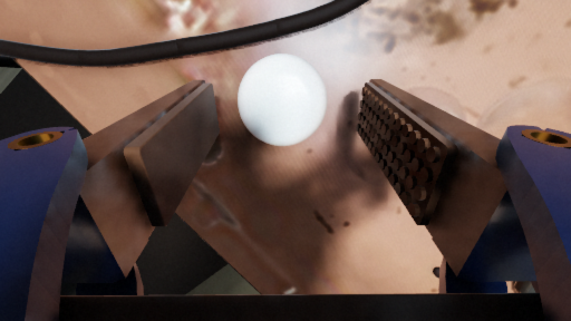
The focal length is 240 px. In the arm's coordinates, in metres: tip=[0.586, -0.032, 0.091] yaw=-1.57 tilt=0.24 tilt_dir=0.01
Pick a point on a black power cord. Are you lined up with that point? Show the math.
Black power cord: at (325, 11)
Spot straight below the gripper: (287, 103)
Gap right in the image ≈ 0.015 m
Gap up in the image ≈ 0.035 m
Image right, in the arm's axes = (cos(yaw), sin(yaw)) = (cos(-1.57), sin(-1.57)) = (0.001, -1.000)
Image up, in the arm's axes = (-sin(yaw), cos(yaw)) = (1.000, 0.001)
Move = gap right × image right + gap up × image up = 0.015 × (0.001, -1.000) + 0.035 × (1.000, 0.001) = (0.035, -0.015) m
Target = tip + move = (0.586, -0.032) + (0.035, -0.015) = (0.621, -0.047) m
Distance to move = √(0.035² + (-0.015)²) = 0.038 m
Lined up (within 0.02 m)? 0.038 ≥ 0.02, so no
